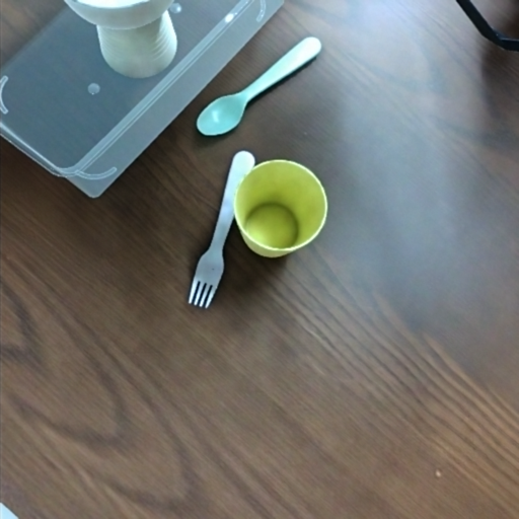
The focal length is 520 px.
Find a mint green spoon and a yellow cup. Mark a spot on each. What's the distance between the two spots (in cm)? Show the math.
Mint green spoon: pixel (224, 115), depth ≈ 52.4 cm
Yellow cup: pixel (268, 197), depth ≈ 49.8 cm
Gap across the image ≈ 9.5 cm
Depth gap = 52.4 - 49.8 = 2.6 cm
Total distance = sqrt(gap across the image^2 + depth gap^2) = sqrt(9.5^2 + 2.6^2) = 9.8 cm
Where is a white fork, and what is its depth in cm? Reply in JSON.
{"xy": [208, 262], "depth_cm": 49.5}
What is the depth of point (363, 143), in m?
0.532
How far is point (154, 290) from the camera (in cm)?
49.0
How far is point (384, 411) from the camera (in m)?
0.486
